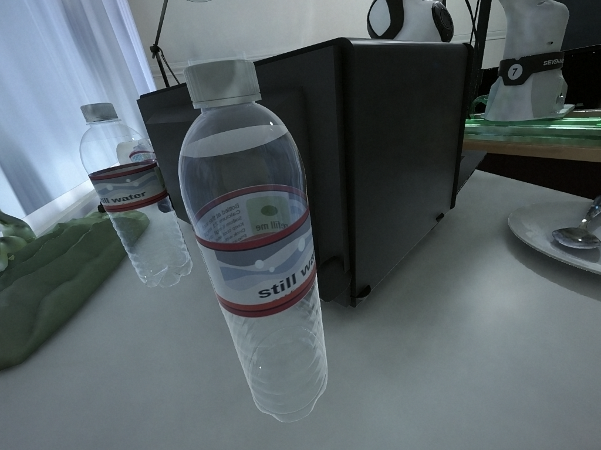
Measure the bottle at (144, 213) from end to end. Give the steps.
Actual size ≈ 17.4 cm
Edge pixels: (98, 120), (178, 281)
Apparent size = sqrt((178 - 98)^2 + (281 - 120)^2) = 180 px
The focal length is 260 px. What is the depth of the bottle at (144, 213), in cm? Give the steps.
Depth = focal length * actual size / apparent size = 260 * 17.4 / 180 = 25.1 cm
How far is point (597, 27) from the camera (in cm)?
82.5
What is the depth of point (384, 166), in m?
0.191
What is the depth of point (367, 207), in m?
0.188
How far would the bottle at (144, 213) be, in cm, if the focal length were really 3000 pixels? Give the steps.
Depth = focal length * actual size / apparent size = 3000 * 17.4 / 180 = 290.0 cm
